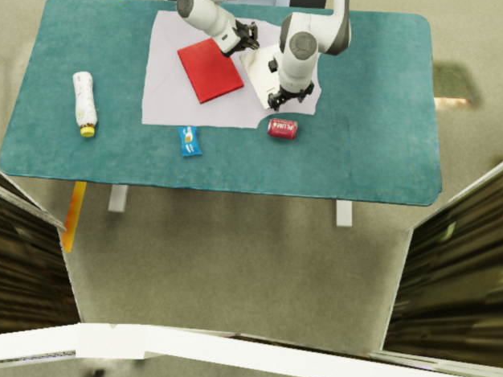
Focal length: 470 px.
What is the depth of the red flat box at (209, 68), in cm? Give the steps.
Actual size ~ 16.1 cm
Edge pixels: (188, 78), (231, 59)
Size in pixels = sqrt((231 - 188)**2 + (78 - 59)**2) = 47 px
Distance from the camera = focal length * actual size / size in pixels = 470 * 16.1 / 47 = 161.0 cm
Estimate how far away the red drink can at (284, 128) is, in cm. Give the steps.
Actual size ~ 9.2 cm
Edge pixels: (268, 126), (297, 131)
Size in pixels = sqrt((297 - 268)**2 + (131 - 126)**2) = 29 px
Distance from the camera = focal length * actual size / size in pixels = 470 * 9.2 / 29 = 149.1 cm
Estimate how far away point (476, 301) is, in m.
1.137
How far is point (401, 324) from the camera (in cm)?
169.0
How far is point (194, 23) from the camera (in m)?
1.292
